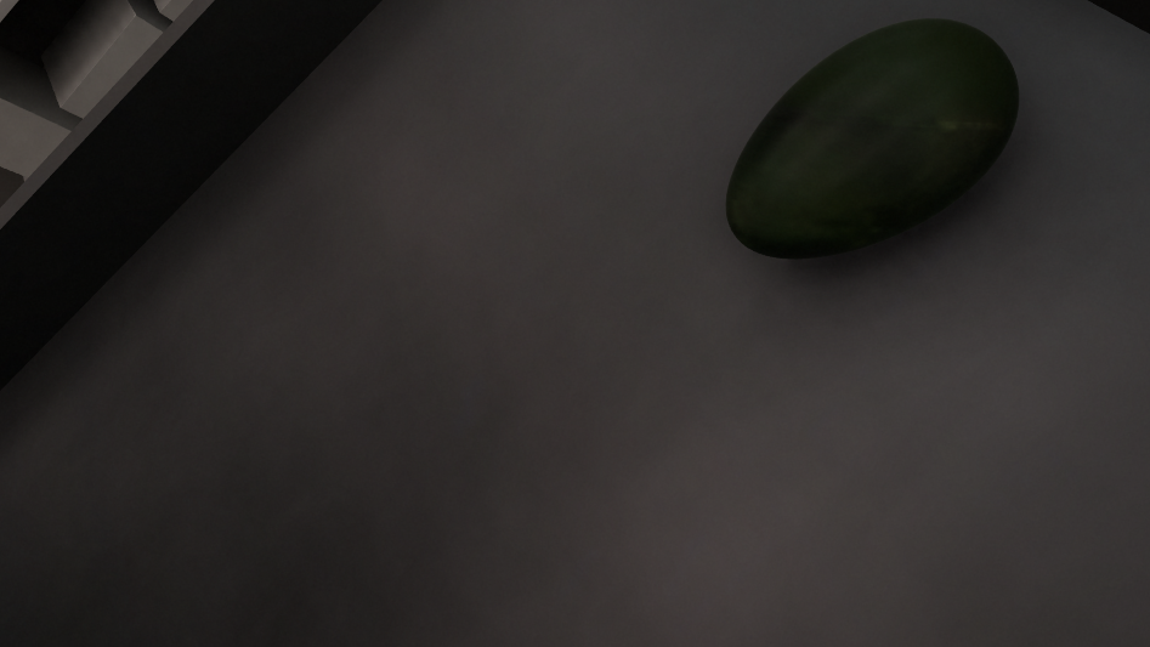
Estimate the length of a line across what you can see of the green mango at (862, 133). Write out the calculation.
Real size ≈ 6.2 cm
Endpoints: (816, 64), (922, 223)
Size in pixels = sqrt((922 - 816)^2 + (223 - 64)^2) = 191 px
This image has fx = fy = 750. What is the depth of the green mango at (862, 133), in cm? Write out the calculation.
Distance from the camera = focal length * real size / size in pixels = 750 * 6.2 / 191 = 24.3 cm
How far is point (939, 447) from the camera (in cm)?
24.2
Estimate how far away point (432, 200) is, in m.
0.395
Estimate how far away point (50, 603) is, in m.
0.427
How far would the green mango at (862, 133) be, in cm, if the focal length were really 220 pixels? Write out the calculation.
Distance from the camera = focal length * real size / size in pixels = 220 * 6.2 / 191 = 7.1 cm
